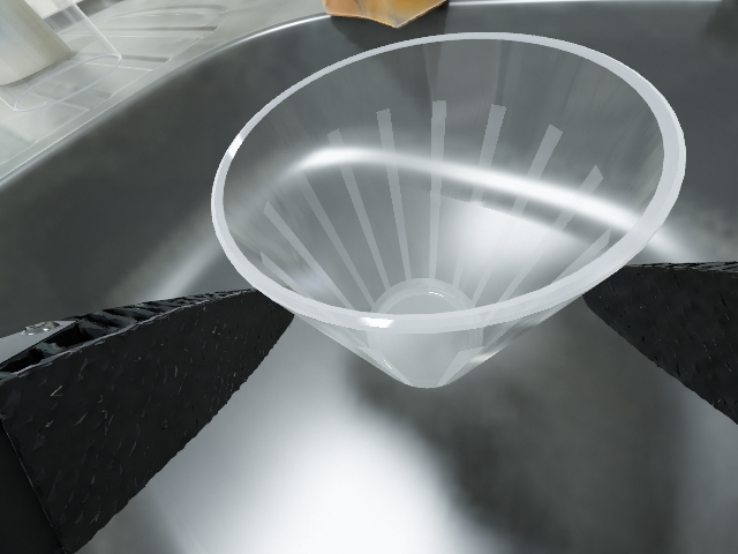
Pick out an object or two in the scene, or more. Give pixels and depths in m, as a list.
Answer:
- ribbed glass (464, 276): 0.152 m

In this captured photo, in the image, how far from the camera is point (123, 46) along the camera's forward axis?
9.83 inches

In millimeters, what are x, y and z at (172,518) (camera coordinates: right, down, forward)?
(-101, 125, 140)

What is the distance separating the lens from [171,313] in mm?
53

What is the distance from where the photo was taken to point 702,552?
101mm

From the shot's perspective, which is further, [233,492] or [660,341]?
[233,492]

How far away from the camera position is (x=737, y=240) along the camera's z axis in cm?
13.6

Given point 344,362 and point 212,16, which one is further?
point 212,16

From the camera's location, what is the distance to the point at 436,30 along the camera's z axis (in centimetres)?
16.9

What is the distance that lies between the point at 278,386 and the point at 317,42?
0.242 meters

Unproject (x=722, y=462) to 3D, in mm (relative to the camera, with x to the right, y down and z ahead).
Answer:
(145, 76, 112)

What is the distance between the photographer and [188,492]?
0.146 m

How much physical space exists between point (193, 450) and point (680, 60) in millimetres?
314

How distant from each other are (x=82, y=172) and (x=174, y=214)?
0.056 m

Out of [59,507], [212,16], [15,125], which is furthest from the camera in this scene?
[212,16]

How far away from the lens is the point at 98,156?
17.1 centimetres

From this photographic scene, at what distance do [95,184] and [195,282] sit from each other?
0.285ft

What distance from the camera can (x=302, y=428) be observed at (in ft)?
0.496
